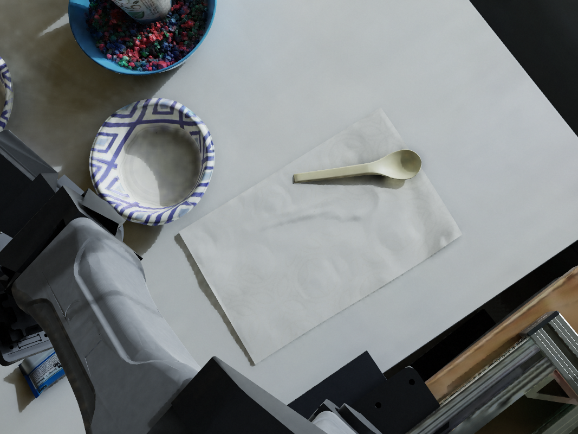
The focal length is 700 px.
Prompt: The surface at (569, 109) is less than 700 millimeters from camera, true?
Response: no

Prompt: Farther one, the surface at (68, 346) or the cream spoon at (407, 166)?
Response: the cream spoon at (407, 166)

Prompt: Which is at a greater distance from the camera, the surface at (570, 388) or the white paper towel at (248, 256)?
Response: the white paper towel at (248, 256)

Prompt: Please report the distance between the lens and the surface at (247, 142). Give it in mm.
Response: about 844 millimeters

